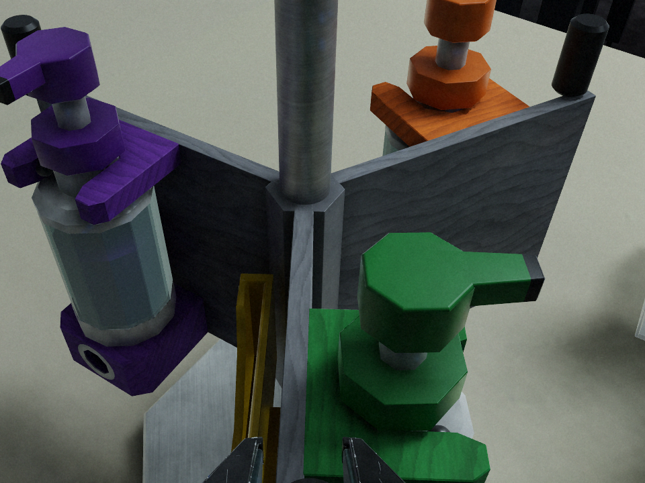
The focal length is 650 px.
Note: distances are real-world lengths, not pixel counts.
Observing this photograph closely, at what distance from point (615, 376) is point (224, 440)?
222 mm

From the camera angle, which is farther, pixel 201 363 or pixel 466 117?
pixel 201 363

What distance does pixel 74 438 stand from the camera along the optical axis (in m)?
0.34

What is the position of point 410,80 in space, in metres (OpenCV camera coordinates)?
(0.032, -0.059, 0.243)

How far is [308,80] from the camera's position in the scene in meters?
0.17

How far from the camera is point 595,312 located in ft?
1.35

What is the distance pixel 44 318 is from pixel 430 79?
0.29m

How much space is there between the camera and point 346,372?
0.464 ft

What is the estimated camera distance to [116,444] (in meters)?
0.34

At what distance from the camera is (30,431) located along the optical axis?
0.34 metres

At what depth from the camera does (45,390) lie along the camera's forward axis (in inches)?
14.18

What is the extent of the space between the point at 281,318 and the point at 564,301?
9.60 inches

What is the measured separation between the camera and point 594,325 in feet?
1.33

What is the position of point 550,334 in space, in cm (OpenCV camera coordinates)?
(13.7, 5.6, 39.8)

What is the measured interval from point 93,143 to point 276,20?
0.242 ft

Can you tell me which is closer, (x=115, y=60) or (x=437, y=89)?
(x=437, y=89)

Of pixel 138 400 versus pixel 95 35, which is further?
pixel 95 35
